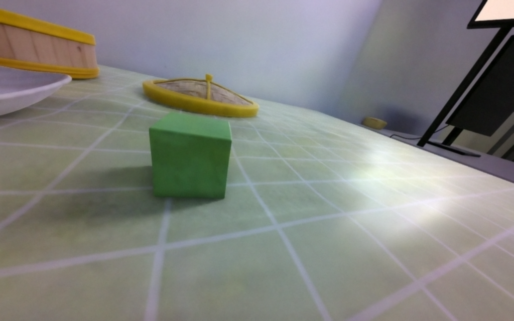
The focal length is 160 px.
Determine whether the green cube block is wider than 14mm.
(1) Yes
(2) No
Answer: 1
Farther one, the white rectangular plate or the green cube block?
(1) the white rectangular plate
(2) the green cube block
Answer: 1
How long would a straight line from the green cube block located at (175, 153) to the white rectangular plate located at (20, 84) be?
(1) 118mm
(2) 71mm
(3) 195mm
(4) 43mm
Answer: 3
